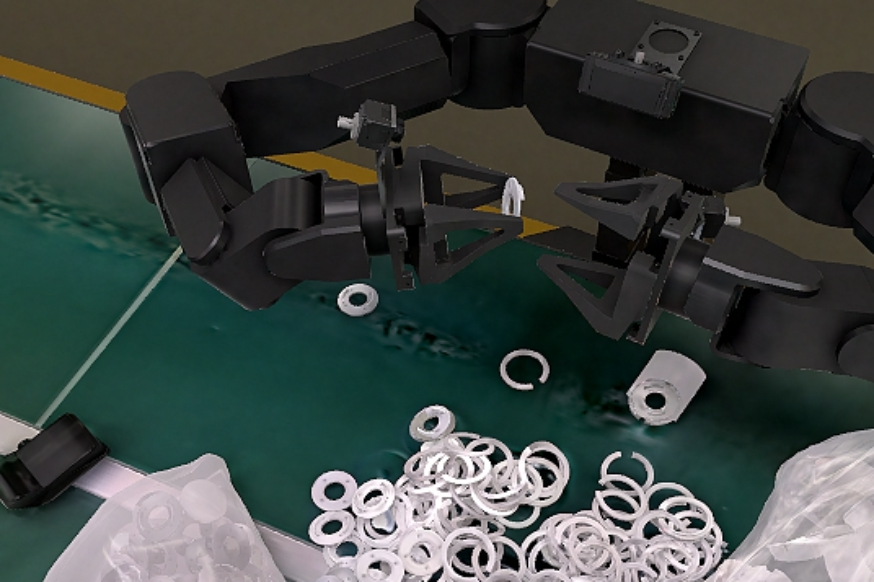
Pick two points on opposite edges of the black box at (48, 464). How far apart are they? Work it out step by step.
Real span ≈ 6.4 cm
Edge pixels: (29, 438), (65, 488)
Apparent span = √((65 - 29)² + (488 - 438)²) = 62 px
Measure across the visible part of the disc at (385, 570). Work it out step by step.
Real span ≈ 4.5 cm
Edge pixels: (355, 570), (404, 570)
Apparent span = 404 - 355 = 49 px
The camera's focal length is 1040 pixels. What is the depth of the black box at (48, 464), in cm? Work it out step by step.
Distance from the camera = focal length × real span / apparent span = 1040 × 6.4 / 62 = 107.4 cm
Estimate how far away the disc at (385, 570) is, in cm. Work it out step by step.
Distance from the camera = focal length × real span / apparent span = 1040 × 4.5 / 49 = 95.5 cm
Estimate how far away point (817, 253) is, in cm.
218.5
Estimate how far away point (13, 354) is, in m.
1.162
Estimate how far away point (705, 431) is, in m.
1.060
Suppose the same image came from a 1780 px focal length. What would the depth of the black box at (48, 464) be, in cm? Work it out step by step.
Distance from the camera = focal length × real span / apparent span = 1780 × 6.4 / 62 = 183.7 cm
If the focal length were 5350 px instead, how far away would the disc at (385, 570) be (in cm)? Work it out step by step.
Distance from the camera = focal length × real span / apparent span = 5350 × 4.5 / 49 = 491.3 cm
